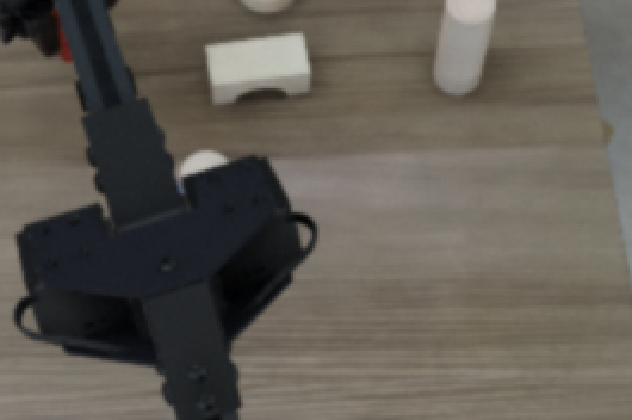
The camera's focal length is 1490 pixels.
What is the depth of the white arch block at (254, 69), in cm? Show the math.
Actual span ≈ 6.0 cm
Edge pixels: (210, 75), (307, 62)
Span in the image = sqrt((307 - 210)^2 + (75 - 62)^2) = 98 px
Depth = focal length * actual span / span in the image = 1490 * 6.0 / 98 = 91.2 cm
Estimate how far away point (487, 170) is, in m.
0.914
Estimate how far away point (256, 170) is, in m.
0.572
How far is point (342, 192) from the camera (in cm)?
90.7
